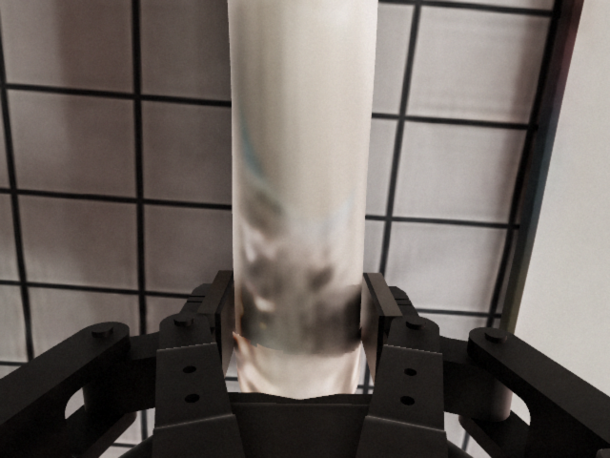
Measure how much further back the point at (320, 297) is relative to the point at (16, 403). In cm, please.
5 cm
The point at (356, 113) or the point at (229, 393), which one's closer?
the point at (229, 393)
The point at (16, 403) to the point at (584, 110), how far (cm)?
18 cm
What's the camera's distance to the point at (584, 110) (cm)?
16 cm
How far does the camera sit from the point at (89, 393) (cm)?
11 cm
Along the viewing direction, how far away is the point at (564, 121) (cm)?
16 cm
Tell me how far it is between the point at (229, 393) and the point at (564, 121). In cm, please.
14 cm
